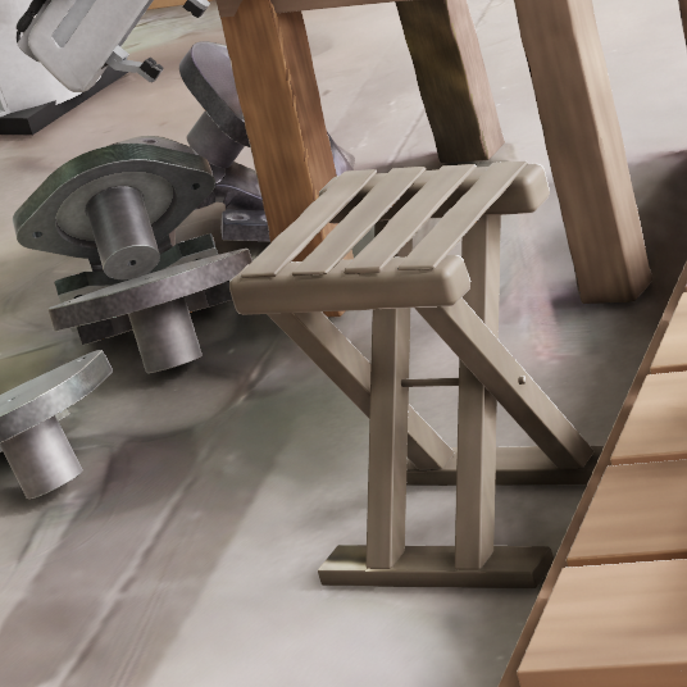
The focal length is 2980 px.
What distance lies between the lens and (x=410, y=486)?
222.0 centimetres

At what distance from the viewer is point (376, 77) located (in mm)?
3080

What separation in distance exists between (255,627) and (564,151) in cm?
51.5

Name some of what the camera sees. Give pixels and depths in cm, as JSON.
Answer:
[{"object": "wooden furniture", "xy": [267, 42], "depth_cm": 245.4}, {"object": "grey metal bracket", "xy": [126, 190], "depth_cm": 255.5}, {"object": "low slatted seat", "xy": [460, 313], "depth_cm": 198.2}]

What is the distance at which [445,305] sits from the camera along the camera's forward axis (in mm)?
1945

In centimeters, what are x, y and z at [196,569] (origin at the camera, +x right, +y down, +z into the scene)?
(-10.8, 16.6, 218.8)

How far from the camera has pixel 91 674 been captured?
2086mm

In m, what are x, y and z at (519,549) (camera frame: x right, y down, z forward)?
(0.122, 0.142, 2.059)

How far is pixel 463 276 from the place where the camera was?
194.9 cm

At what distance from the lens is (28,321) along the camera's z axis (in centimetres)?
271.8

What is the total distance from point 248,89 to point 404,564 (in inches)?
21.91

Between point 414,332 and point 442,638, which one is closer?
point 442,638

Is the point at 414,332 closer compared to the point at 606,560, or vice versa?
the point at 606,560

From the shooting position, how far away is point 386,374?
2.097m

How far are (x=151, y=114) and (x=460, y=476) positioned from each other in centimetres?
118.3

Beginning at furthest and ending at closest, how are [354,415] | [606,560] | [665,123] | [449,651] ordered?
[665,123] > [354,415] > [449,651] > [606,560]

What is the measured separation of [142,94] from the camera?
3.230 m

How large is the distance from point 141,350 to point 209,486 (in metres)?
0.233
